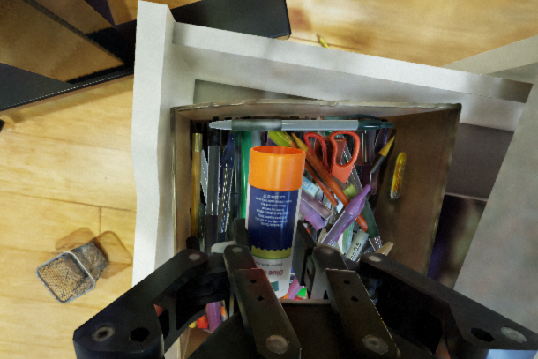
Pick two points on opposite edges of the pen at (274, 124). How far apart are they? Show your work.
Physical span ≈ 13.9 cm
Edge pixels: (206, 127), (386, 121)
Apparent span = √((386 − 206)² + (127 − 121)²) = 180 px
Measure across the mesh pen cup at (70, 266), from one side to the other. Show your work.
Physical span ≈ 10.0 cm
Edge pixels: (62, 252), (86, 293)
Apparent span = √((86 − 62)² + (293 − 252)²) = 48 px
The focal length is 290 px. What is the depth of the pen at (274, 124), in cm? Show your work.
Depth = focal length × physical span / apparent span = 290 × 13.9 / 180 = 22.4 cm
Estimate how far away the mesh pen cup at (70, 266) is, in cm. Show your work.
Depth = focal length × physical span / apparent span = 290 × 10.0 / 48 = 60.4 cm
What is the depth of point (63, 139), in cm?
63.4
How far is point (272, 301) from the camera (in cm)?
8.8
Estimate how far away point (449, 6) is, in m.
0.57
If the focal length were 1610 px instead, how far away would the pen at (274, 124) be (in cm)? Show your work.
Depth = focal length × physical span / apparent span = 1610 × 13.9 / 180 = 124.3 cm
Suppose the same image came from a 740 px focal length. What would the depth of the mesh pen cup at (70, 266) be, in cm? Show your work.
Depth = focal length × physical span / apparent span = 740 × 10.0 / 48 = 154.2 cm
